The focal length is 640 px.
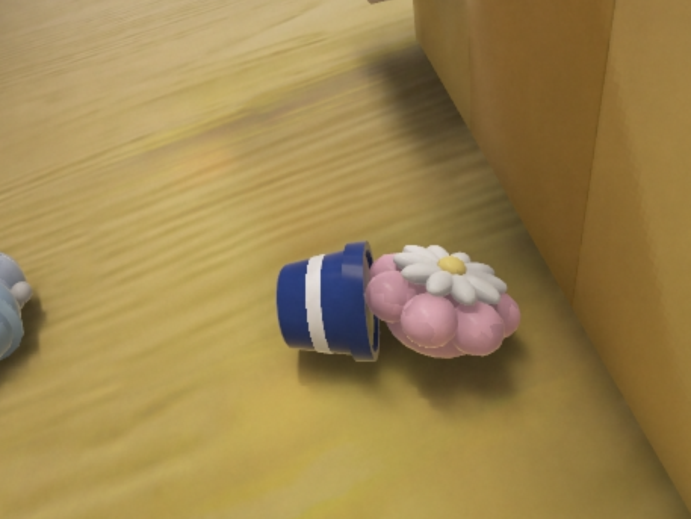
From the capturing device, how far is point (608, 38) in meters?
0.09

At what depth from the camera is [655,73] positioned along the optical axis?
8.1cm

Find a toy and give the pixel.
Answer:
[353,289]

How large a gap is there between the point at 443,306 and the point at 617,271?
0.03 metres

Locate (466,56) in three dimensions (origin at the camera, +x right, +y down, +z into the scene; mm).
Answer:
(31, -52, 165)

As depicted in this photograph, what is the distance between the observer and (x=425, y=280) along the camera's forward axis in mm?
114

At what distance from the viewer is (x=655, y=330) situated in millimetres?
96

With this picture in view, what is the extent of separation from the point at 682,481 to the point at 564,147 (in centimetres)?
5.7

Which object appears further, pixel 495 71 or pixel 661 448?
pixel 495 71

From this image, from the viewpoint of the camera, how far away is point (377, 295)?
114mm

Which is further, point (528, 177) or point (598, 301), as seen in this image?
point (528, 177)

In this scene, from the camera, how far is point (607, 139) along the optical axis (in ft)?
0.32

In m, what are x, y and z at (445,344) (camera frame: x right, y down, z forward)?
(0.018, 0.015, 0.114)

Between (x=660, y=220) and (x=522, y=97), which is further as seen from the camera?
(x=522, y=97)

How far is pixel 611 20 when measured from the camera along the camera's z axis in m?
0.09

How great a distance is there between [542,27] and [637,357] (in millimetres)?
58

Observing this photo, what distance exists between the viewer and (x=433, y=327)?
107 millimetres

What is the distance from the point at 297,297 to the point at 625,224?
0.06 metres
